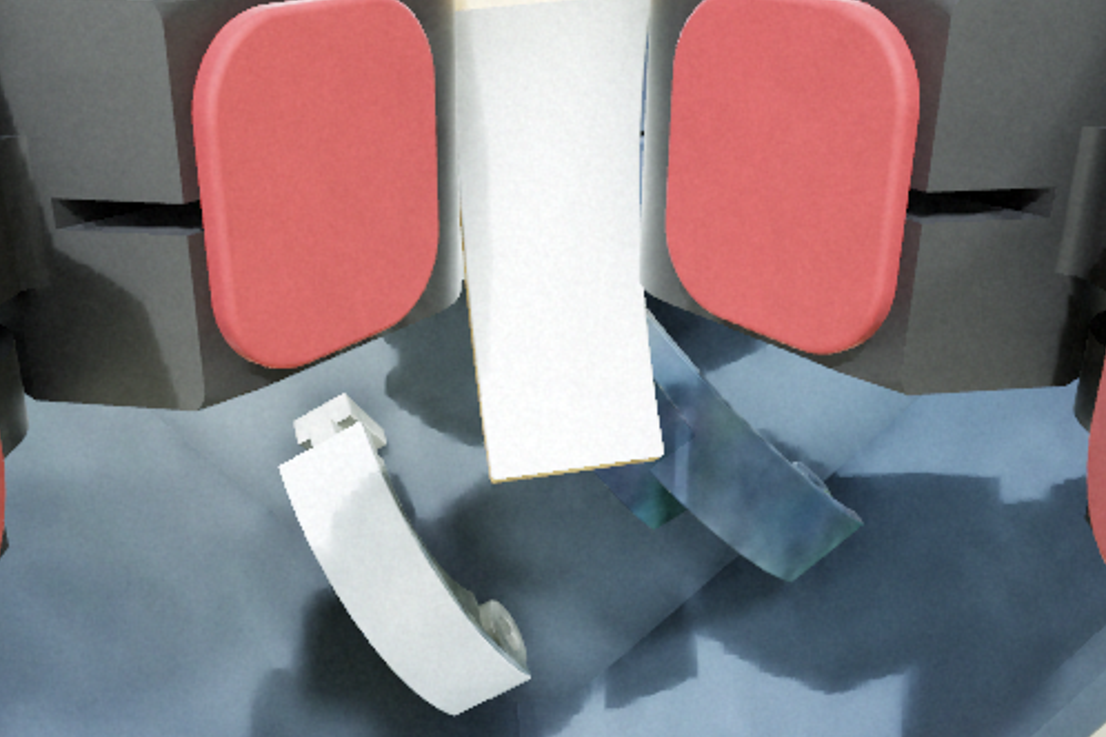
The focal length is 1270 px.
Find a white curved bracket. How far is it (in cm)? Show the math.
Pixel: (409, 638)
Edges: (295, 420), (488, 699)
Size in the image = sqrt((488 - 295)^2 + (699 - 420)^2) = 339 px
Physical size: about 7.5 cm
Depth = focal length * physical size / size in the image = 1270 * 7.5 / 339 = 28.1 cm
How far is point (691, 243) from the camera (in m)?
0.138
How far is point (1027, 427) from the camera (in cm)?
25.1
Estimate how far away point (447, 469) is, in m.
0.292
